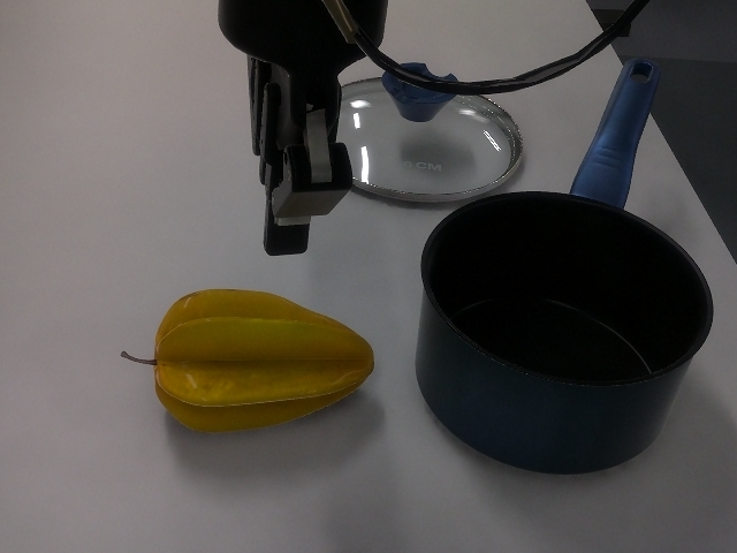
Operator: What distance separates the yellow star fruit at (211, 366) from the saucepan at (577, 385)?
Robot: 20.1cm
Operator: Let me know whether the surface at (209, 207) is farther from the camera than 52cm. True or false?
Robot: True
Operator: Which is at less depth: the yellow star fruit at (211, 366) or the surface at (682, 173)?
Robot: The yellow star fruit at (211, 366)
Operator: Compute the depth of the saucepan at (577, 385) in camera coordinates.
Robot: 62.6cm
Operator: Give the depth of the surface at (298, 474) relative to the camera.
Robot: 66.9cm
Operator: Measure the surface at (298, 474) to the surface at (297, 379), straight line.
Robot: 5.4cm
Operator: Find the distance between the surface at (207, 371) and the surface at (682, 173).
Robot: 46.8cm
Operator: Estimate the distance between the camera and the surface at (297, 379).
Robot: 66.4cm
